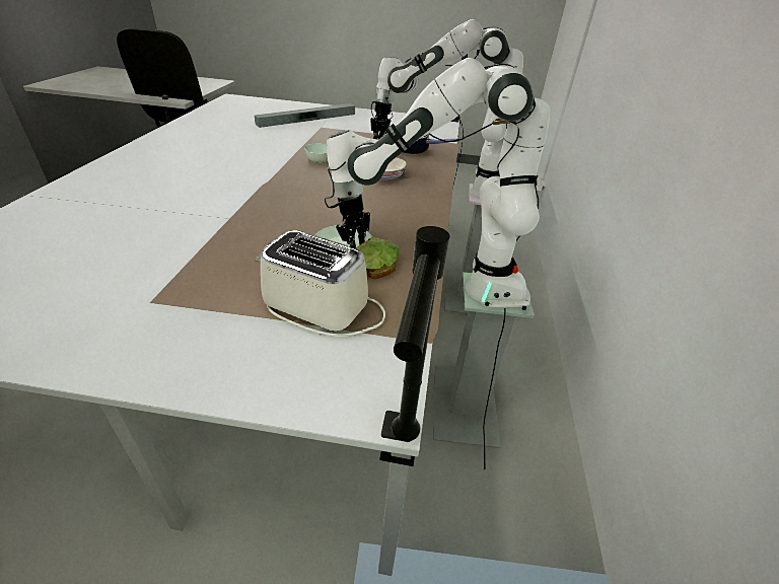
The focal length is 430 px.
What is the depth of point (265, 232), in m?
1.488
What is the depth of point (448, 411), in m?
1.839
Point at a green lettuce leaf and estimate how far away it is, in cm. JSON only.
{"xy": [384, 250], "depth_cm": 133.8}
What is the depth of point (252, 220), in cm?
154.9
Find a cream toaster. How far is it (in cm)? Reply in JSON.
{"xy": [310, 287], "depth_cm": 104.3}
